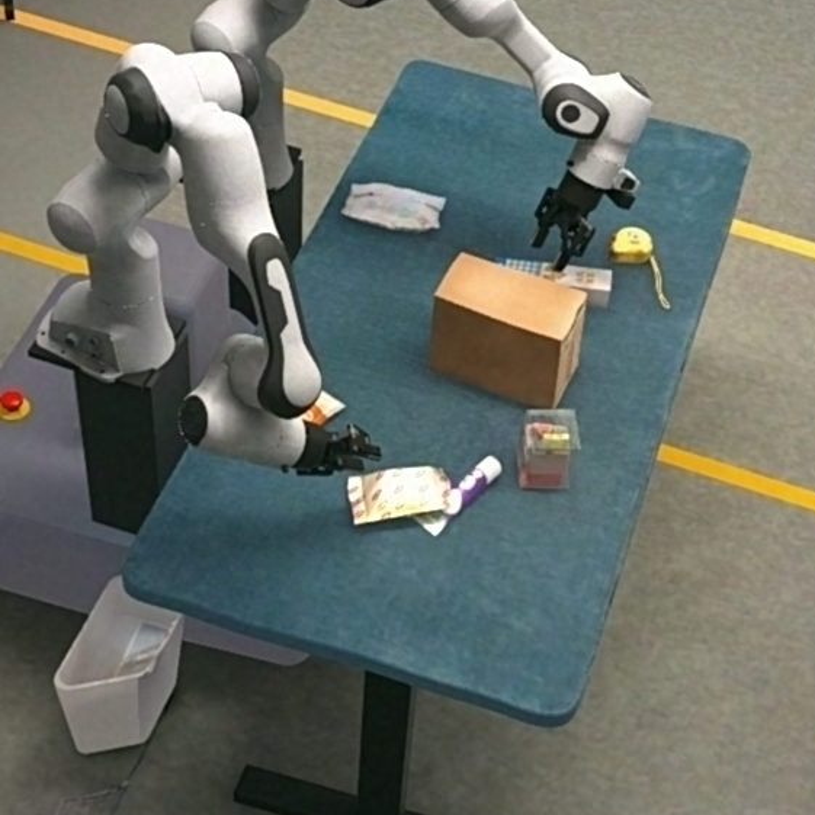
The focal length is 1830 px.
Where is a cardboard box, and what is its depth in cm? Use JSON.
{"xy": [491, 346], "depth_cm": 300.6}
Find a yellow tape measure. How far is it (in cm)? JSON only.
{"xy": [628, 244], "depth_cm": 330.7}
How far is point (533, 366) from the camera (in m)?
3.002
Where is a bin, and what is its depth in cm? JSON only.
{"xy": [108, 693], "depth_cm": 322.8}
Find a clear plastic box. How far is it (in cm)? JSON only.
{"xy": [544, 459], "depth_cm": 289.1}
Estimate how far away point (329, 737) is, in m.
3.468
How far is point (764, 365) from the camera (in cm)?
427.1
